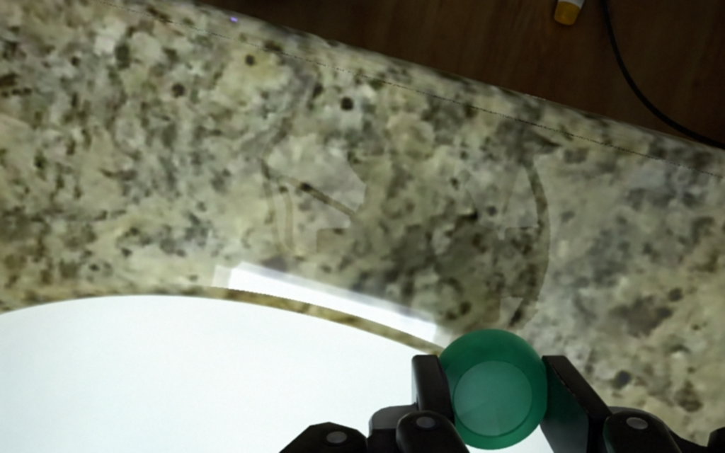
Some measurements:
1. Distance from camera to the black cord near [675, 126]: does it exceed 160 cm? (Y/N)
N.
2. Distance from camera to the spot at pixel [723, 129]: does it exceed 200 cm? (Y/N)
N.
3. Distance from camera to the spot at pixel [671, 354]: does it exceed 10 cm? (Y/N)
Y.
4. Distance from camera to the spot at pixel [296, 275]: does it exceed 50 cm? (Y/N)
N.
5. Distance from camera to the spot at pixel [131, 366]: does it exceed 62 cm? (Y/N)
N.
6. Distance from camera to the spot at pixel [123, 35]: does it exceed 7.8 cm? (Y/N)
Y.
